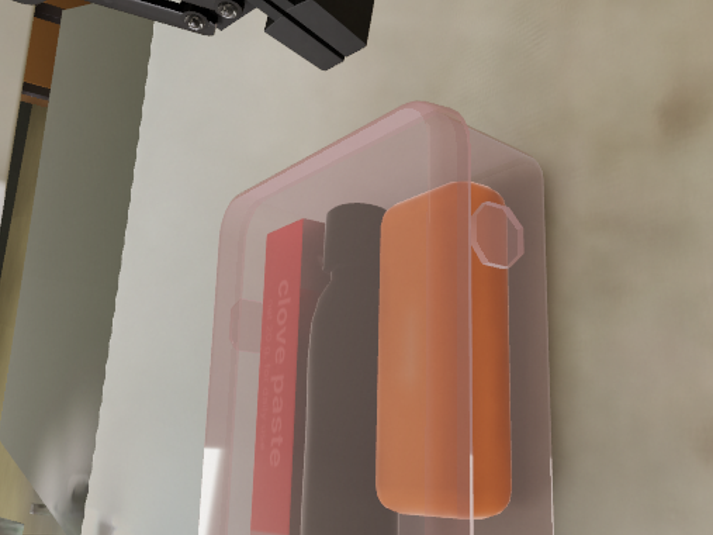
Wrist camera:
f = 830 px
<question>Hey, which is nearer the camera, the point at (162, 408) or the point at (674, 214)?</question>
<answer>The point at (674, 214).</answer>
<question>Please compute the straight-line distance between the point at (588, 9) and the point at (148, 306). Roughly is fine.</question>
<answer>28cm.</answer>
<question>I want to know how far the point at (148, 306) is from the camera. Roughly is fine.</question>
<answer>42cm.</answer>
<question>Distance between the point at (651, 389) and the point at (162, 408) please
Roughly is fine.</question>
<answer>26cm.</answer>
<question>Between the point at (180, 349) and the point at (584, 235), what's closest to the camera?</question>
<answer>The point at (584, 235).</answer>
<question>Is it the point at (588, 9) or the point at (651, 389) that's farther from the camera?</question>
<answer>The point at (588, 9).</answer>
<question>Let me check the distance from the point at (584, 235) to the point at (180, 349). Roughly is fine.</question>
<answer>23cm.</answer>
